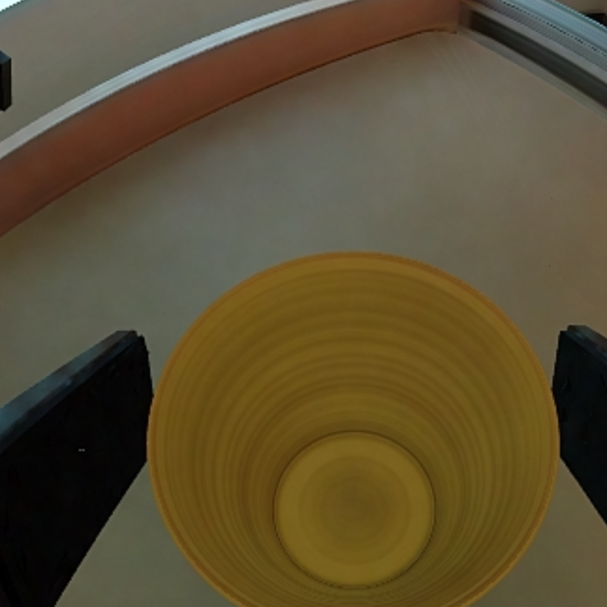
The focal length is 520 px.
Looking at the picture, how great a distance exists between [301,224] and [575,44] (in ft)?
1.182

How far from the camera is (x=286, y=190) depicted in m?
0.387

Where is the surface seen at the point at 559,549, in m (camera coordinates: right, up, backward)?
(0.133, -0.127, -0.224)

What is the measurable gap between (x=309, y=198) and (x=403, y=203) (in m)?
0.069

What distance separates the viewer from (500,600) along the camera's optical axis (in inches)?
8.40

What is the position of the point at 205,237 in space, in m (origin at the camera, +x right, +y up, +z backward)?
(-0.071, 0.048, -0.367)

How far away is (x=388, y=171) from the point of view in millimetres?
391

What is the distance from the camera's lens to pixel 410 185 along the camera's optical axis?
1.250ft

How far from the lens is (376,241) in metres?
0.351

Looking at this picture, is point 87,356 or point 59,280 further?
point 59,280

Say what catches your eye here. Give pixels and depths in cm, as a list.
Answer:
- yellow plastic cup [324, 442]: 16.7 cm

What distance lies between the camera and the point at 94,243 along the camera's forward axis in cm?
37.8

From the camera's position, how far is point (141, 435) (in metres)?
0.089

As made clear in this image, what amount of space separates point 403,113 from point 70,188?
0.990 feet

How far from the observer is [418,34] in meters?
0.530

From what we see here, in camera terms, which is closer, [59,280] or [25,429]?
[25,429]

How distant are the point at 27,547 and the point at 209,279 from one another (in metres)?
0.300
